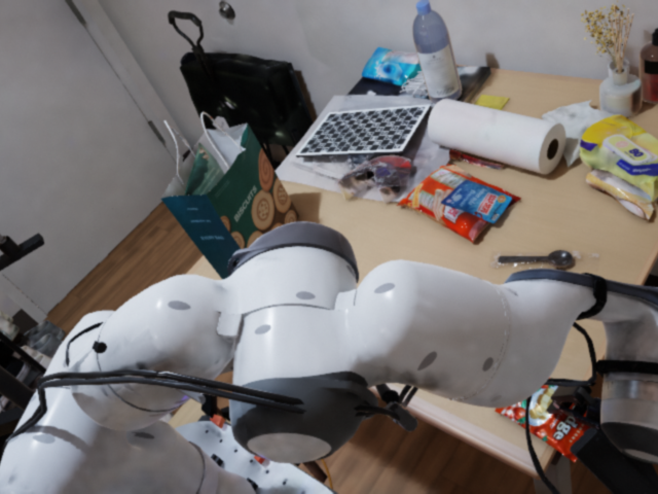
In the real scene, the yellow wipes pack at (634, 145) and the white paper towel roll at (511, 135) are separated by 0.23 meters, point to point.
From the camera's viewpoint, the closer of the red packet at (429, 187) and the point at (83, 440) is the point at (83, 440).
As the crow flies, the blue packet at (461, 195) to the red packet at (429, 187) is 0.07 meters.
